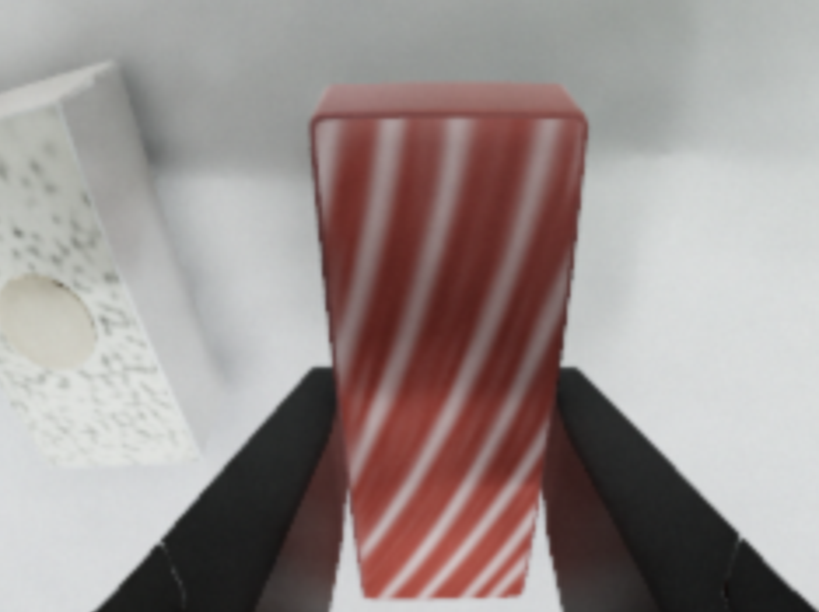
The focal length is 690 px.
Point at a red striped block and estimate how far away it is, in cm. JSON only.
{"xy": [425, 456], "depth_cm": 8.2}
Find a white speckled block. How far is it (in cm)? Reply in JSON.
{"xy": [117, 337], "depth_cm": 10.6}
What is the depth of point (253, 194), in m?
0.117
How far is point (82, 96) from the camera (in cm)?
9.0
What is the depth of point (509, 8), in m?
0.100
